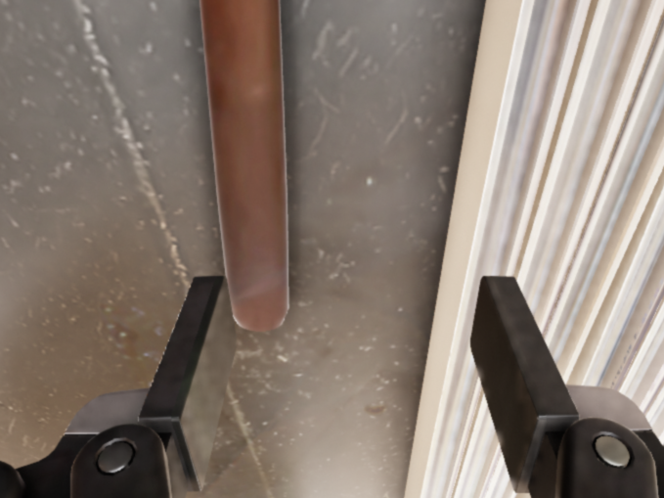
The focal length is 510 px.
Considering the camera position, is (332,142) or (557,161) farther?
(332,142)

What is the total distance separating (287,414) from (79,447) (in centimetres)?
28.9

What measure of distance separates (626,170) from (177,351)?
18.6 centimetres

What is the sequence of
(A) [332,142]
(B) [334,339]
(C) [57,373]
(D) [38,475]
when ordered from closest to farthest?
(D) [38,475] → (A) [332,142] → (B) [334,339] → (C) [57,373]

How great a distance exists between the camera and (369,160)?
23.0cm

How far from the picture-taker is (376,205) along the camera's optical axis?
0.805ft

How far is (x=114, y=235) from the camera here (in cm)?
25.8

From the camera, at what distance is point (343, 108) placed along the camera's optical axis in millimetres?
214

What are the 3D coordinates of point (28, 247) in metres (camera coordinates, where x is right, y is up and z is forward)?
(-0.156, 0.001, 0.263)

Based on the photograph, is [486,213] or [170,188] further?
[170,188]

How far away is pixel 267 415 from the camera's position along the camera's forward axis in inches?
14.03

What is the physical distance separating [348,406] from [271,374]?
2.43 inches

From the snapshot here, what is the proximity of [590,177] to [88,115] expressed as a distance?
8.11 inches

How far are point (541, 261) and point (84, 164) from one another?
0.698ft

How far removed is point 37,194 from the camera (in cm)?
24.2

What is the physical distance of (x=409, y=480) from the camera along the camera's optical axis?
397 millimetres

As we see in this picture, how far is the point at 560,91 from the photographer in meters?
0.166

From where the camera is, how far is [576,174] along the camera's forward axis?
19.9 centimetres

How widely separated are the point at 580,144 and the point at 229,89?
135 mm

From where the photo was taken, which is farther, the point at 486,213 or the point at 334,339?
the point at 334,339

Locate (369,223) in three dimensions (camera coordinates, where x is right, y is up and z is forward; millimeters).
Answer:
(19, 13, 252)

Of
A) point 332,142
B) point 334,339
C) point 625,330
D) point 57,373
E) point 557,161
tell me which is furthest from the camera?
point 57,373

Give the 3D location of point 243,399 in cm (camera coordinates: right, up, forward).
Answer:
(-6.0, -10.2, 34.5)
